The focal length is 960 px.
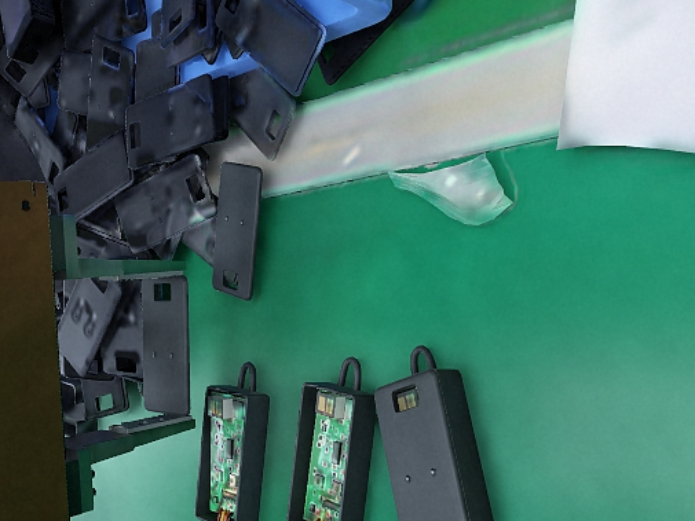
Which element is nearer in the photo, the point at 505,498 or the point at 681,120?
the point at 681,120

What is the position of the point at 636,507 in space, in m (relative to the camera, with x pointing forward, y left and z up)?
(0.325, -0.098, -0.084)

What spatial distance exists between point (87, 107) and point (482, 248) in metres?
0.278

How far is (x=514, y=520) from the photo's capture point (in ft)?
1.181

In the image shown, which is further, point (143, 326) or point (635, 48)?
point (143, 326)

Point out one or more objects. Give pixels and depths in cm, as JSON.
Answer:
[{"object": "black housing cover", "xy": [165, 341], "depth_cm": 46.4}, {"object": "clear plastic scrap", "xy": [480, 204], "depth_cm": 38.1}]

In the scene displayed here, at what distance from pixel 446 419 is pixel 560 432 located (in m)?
0.043

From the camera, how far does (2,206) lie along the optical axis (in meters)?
0.376

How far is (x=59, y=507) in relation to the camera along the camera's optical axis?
391 millimetres

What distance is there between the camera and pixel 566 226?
0.355 metres

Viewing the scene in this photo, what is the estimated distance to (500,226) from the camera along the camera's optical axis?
377mm

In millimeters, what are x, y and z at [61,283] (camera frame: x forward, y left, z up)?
(561, 169, -14)

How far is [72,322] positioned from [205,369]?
0.092 m

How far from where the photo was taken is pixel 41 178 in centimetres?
57.6

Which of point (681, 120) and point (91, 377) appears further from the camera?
point (91, 377)

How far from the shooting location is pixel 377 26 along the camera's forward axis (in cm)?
43.7

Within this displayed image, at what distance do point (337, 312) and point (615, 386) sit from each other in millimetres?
145

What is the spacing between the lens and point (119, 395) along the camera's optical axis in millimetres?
553
